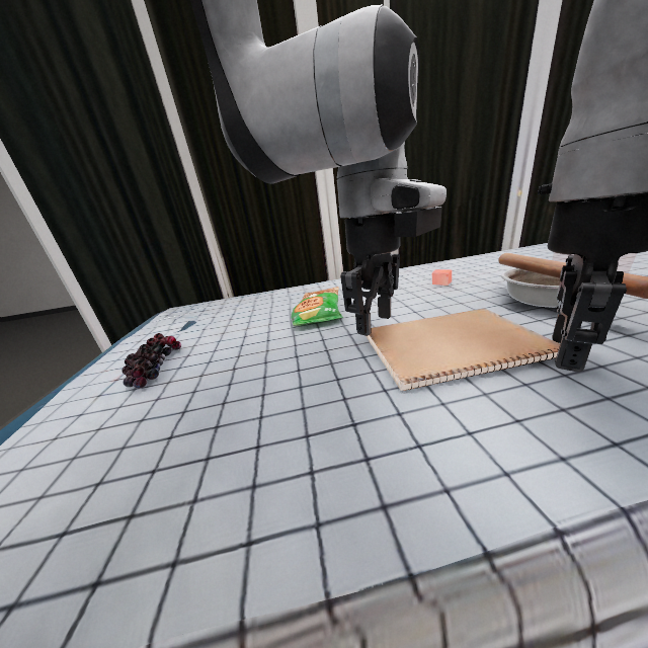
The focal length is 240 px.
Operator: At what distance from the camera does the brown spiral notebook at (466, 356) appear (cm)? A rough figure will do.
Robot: About 30 cm
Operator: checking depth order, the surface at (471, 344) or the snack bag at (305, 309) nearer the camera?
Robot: The surface at (471, 344)
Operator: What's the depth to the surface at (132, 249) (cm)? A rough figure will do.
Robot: About 79 cm
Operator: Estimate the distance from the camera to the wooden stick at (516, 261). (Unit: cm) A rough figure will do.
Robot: About 48 cm
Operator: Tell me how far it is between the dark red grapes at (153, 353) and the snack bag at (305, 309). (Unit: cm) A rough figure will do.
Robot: About 27 cm
